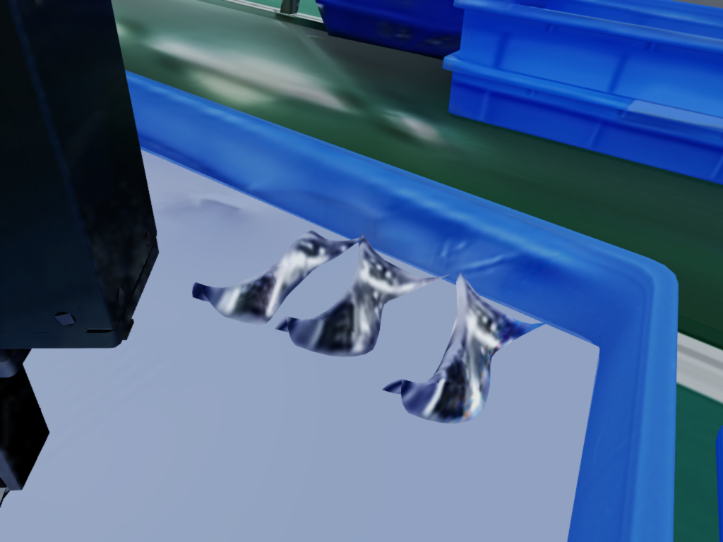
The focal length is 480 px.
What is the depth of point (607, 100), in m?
0.541
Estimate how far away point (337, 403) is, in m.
0.245
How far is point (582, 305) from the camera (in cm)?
30.0
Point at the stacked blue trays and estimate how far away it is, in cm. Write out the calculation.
Position in the image: (578, 110)
Edge pixels: (576, 146), (591, 91)
Apparent size = √((591 − 576)² + (146 − 91)²) = 57 px
Real size ≈ 7.0 cm
Depth = focal length × real size ÷ apparent size = 480 × 7.0 ÷ 57 = 58.9 cm
